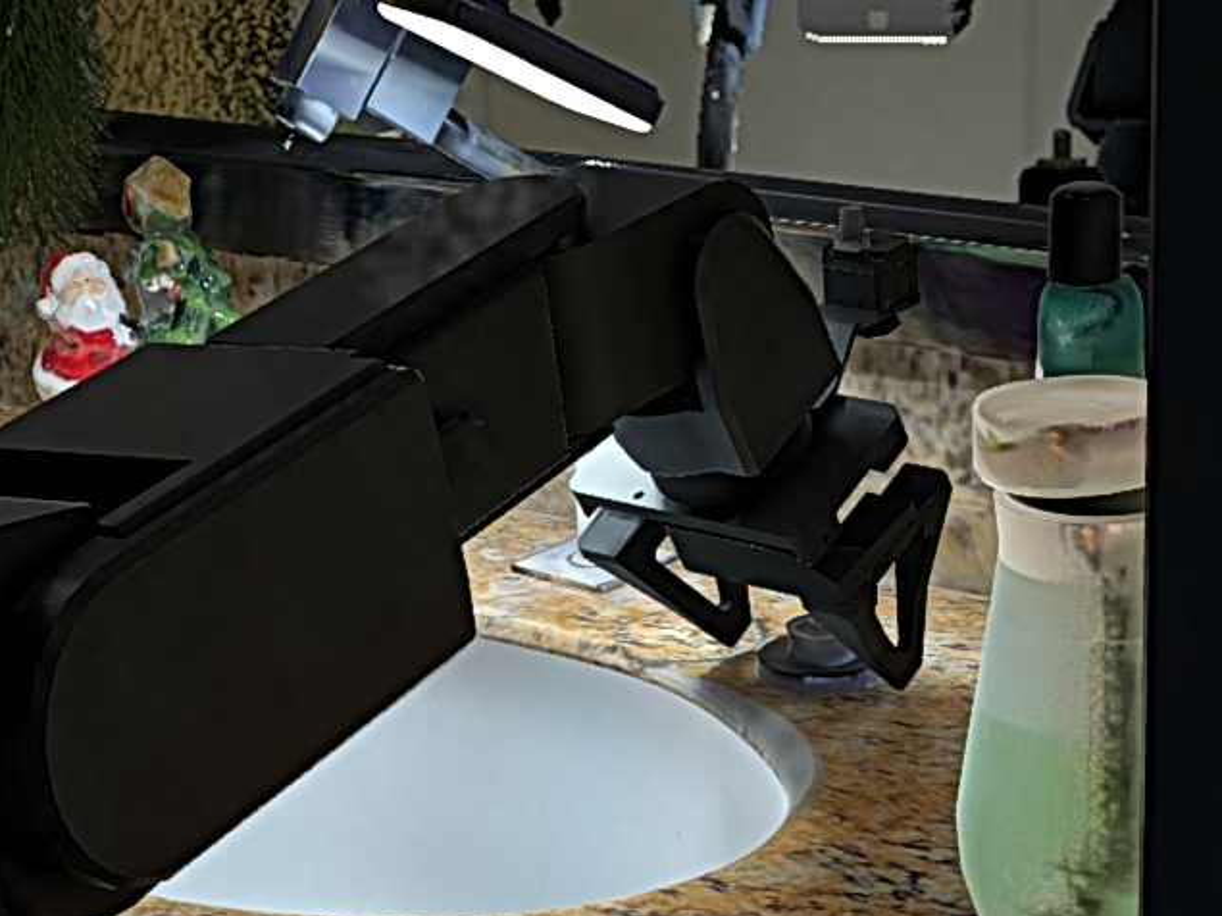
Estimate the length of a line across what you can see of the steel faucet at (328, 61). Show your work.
Actual size ≈ 3.5 cm
Edge pixels: (288, 40), (372, 84)
Size in the image = sqrt((372 - 288)^2 + (84 - 40)^2) = 95 px
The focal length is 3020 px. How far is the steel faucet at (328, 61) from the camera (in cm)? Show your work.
Distance = focal length * actual size / size in the image = 3020 * 3.5 / 95 = 111.3 cm
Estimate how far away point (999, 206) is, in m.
1.08
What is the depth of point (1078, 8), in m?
1.04
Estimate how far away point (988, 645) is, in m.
0.83
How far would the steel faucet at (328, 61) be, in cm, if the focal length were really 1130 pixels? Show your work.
Distance = focal length * actual size / size in the image = 1130 * 3.5 / 95 = 41.6 cm
